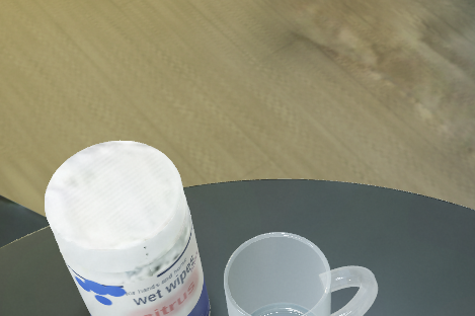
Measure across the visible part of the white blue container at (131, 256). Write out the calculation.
True size ≈ 10.5 cm
Opposite edges: (72, 277), (193, 228)
Apparent size = sqrt((193 - 72)^2 + (277 - 228)^2) = 131 px
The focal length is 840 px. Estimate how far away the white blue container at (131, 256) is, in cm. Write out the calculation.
Depth = focal length * true size / apparent size = 840 * 10.5 / 131 = 67.3 cm
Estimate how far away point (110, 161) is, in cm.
66.7
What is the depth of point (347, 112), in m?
1.96
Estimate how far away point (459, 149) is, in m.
1.90
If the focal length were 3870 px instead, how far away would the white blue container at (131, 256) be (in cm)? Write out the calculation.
Depth = focal length * true size / apparent size = 3870 * 10.5 / 131 = 310.2 cm
